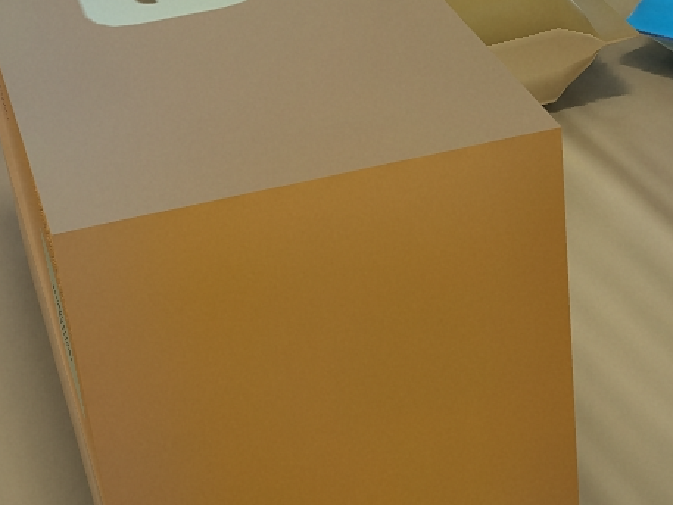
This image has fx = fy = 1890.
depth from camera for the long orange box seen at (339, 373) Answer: Maybe 26.3cm.
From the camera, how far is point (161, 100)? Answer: About 27.6cm.
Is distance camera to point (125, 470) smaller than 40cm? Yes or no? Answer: yes
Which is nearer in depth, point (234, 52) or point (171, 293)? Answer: Pretty sure it's point (171, 293).
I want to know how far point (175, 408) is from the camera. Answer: Depth: 25.9cm.
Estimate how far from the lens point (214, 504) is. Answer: Point (214, 504) sits about 26.7cm away.
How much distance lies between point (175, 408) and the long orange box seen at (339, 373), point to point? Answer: Close to 2.3cm.
